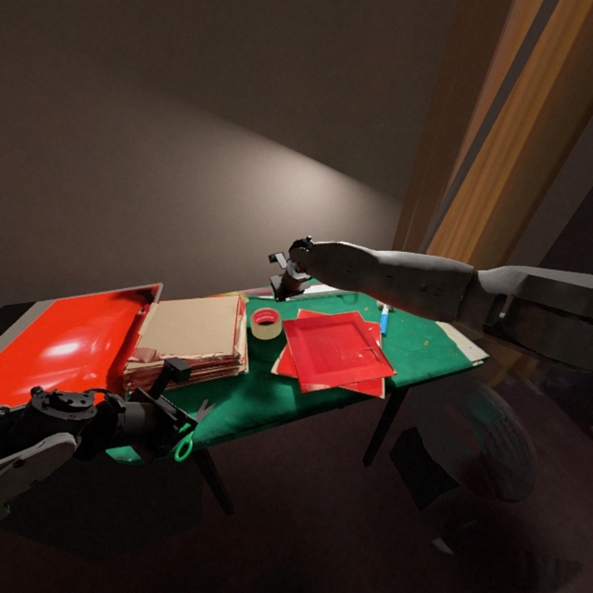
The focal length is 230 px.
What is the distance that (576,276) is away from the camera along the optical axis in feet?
0.948

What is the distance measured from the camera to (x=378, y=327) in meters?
0.704

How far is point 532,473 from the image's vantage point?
721 millimetres

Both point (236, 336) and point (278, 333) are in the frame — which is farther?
point (278, 333)

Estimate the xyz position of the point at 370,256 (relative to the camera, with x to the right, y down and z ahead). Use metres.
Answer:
(0.134, -0.073, 0.419)

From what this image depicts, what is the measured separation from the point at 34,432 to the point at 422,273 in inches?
19.84

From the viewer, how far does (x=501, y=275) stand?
0.316 meters

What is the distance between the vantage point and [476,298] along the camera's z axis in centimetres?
32.3

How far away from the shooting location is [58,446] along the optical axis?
8.99 inches

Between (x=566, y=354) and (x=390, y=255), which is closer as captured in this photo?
(x=566, y=354)

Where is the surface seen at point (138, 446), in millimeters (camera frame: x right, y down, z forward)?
(-235, 223, 344)

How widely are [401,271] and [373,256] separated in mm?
61

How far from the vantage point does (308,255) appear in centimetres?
48.9

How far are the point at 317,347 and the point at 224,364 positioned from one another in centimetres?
24.4

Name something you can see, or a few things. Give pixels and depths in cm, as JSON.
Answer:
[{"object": "red rectangular sheet", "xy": [281, 368], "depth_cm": 57.7}, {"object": "cardboard sheet", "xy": [169, 324], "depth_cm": 61.2}, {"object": "beige tape roll", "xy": [271, 333], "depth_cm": 67.3}]

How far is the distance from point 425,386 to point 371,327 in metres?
0.550

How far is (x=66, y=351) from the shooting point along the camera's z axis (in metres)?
0.572

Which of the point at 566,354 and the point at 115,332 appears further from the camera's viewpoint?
the point at 115,332
